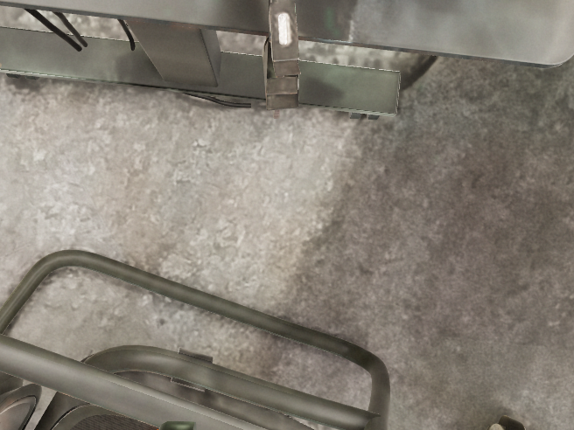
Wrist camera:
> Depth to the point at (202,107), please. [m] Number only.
1.26
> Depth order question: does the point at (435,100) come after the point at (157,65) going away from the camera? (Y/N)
Y
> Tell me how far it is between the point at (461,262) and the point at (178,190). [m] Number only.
0.47
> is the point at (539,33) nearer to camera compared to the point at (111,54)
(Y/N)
Y
